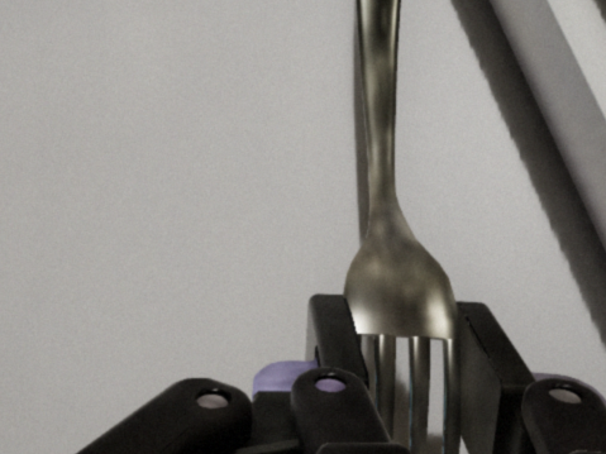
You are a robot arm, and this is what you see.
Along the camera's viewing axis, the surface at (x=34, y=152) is 275 mm out.
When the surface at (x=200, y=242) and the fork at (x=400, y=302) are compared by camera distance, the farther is the surface at (x=200, y=242).
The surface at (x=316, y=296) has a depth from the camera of 162 mm.
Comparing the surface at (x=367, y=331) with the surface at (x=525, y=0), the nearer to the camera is the surface at (x=367, y=331).
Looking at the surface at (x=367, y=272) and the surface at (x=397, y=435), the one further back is the surface at (x=397, y=435).
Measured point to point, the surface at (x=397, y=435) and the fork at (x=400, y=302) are 84 mm apart.
